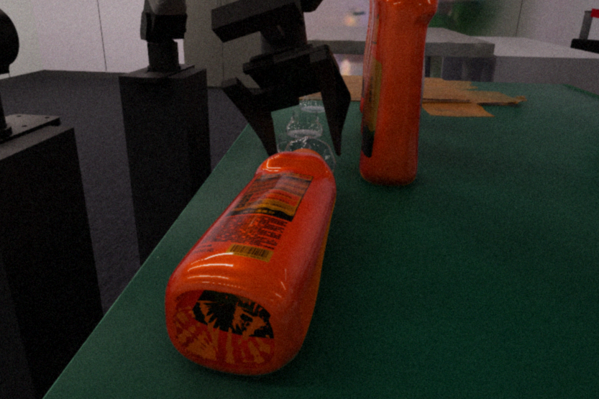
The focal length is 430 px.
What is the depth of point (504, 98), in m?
1.015
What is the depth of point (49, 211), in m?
0.491
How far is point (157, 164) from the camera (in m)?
0.934
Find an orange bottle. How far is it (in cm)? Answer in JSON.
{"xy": [217, 325], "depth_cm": 24.3}
